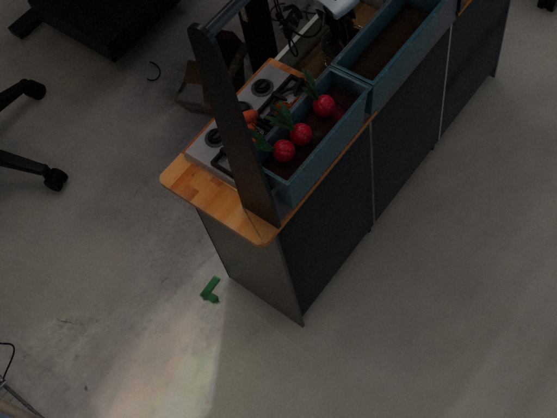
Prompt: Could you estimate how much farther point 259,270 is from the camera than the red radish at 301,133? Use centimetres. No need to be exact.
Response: roughly 43 centimetres

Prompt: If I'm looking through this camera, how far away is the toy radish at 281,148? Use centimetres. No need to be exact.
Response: roughly 121 centimetres

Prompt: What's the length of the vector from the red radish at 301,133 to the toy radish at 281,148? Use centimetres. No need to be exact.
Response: roughly 5 centimetres

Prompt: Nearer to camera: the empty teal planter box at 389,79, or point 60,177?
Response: the empty teal planter box at 389,79

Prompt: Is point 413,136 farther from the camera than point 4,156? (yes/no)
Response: no

